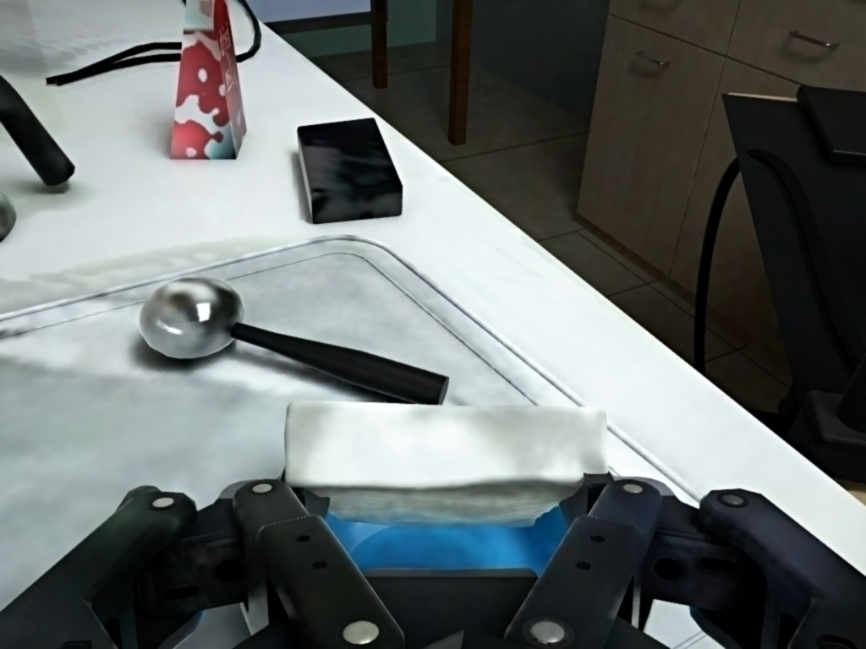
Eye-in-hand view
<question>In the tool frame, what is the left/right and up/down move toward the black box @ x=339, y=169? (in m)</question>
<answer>Slide 0.073 meters to the left and 0.070 meters up.</answer>
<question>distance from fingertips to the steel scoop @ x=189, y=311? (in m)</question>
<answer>Distance is 0.218 meters.</answer>
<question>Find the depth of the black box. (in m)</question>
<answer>0.539 meters or so.</answer>
